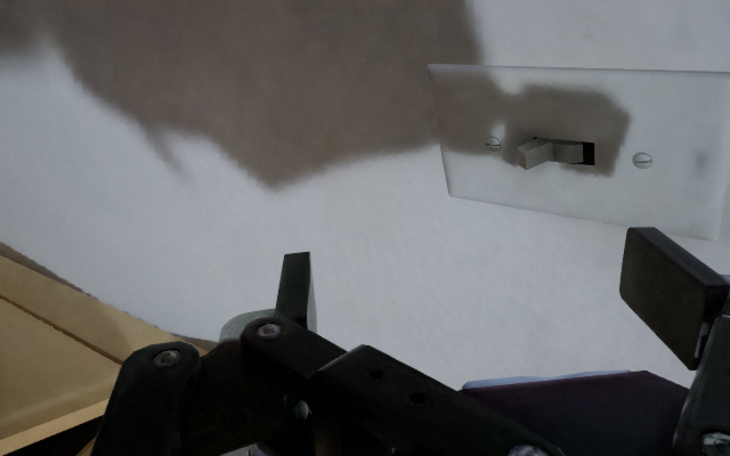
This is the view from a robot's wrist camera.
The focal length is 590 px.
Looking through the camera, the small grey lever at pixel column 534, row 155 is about 9.2 in away.
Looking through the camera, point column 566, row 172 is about 9.4 in away.
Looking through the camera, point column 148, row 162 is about 17.7 in away.
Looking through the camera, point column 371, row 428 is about 3.4 in away.
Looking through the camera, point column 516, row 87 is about 9.0 in away.
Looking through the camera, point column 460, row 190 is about 11.0 in away.
